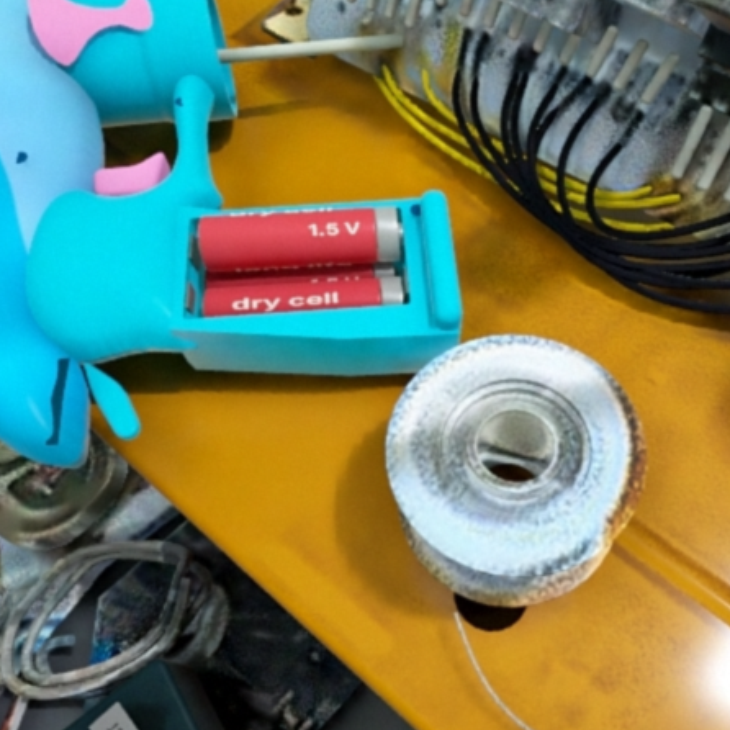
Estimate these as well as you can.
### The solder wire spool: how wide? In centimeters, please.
about 5.4 cm

